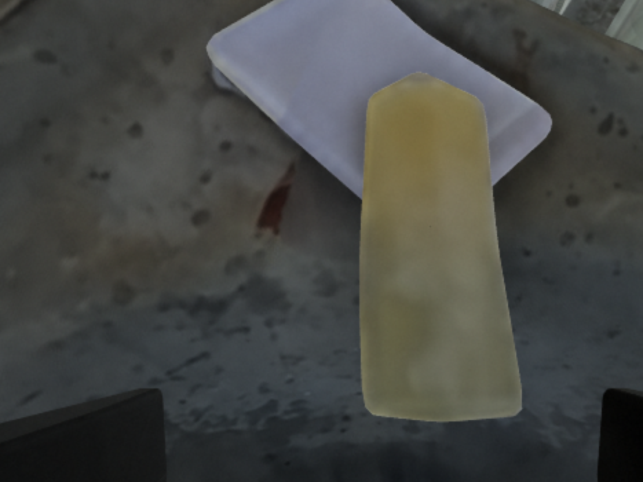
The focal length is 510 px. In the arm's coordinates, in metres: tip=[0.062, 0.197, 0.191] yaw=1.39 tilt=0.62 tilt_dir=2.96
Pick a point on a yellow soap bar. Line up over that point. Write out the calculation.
Yellow soap bar: pixel (433, 364)
Spot straight below the gripper: (355, 456)
Gap right in the picture ≈ 0.015 m
Gap up in the picture ≈ 0.017 m
Picture right, in the arm's axes = (cos(yaw), sin(yaw)) = (cos(1.39), sin(1.39)) = (0.180, 0.984)
Picture up, in the arm's axes = (-sin(yaw), cos(yaw)) = (-0.984, 0.180)
Move = gap right × picture right + gap up × picture up = 0.015 × (0.180, 0.984) + 0.017 × (-0.984, 0.180) = (-0.014, 0.018) m
Target = tip + move = (0.062, 0.197) + (-0.014, 0.018) = (0.048, 0.215) m
Length of the move = √((-0.014)² + 0.018²) = 0.023 m
Lined up before the move (within 0.02 m)? 0.023 ≥ 0.02, so no
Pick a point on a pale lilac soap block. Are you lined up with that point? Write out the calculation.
Pale lilac soap block: pixel (311, 29)
Spot straight below the gripper: (355, 456)
Gap right in the picture ≈ -0.017 m
Gap up in the picture ≈ 0.125 m
Picture right, in the arm's axes = (cos(yaw), sin(yaw)) = (cos(1.39), sin(1.39)) = (0.180, 0.984)
Picture up, in the arm's axes = (-sin(yaw), cos(yaw)) = (-0.984, 0.180)
Move = gap right × picture right + gap up × picture up = -0.017 × (0.180, 0.984) + 0.125 × (-0.984, 0.180) = (-0.126, 0.006) m
Target = tip + move = (0.062, 0.197) + (-0.126, 0.006) = (-0.064, 0.203) m
Length of the move = √((-0.126)² + 0.006²) = 0.126 m
Lined up (within 0.02 m)? 0.126 ≥ 0.02, so no
